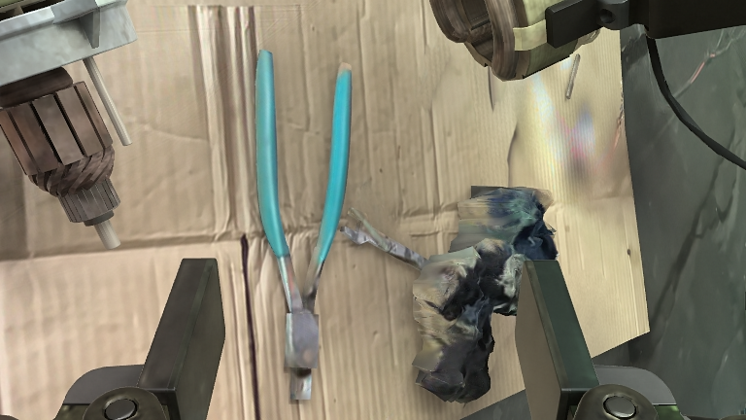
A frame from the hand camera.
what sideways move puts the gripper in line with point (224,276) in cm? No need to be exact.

Left: 9 centimetres

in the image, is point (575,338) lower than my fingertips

Yes

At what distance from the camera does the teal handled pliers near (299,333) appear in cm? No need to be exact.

56 centimetres

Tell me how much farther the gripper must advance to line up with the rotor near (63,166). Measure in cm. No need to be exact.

18 centimetres

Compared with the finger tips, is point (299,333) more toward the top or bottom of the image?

Bottom

